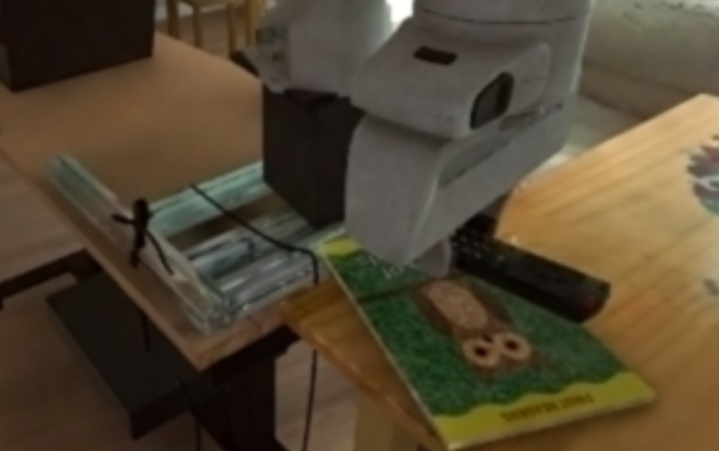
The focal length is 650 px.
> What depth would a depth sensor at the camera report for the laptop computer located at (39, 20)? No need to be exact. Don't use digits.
One hundred nineteen centimetres.
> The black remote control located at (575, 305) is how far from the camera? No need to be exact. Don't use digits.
Forty-one centimetres.
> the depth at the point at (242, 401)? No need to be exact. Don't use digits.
One hundred thirty-one centimetres.
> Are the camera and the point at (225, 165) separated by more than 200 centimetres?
No.
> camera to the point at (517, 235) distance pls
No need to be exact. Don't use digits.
Fifty-seven centimetres.
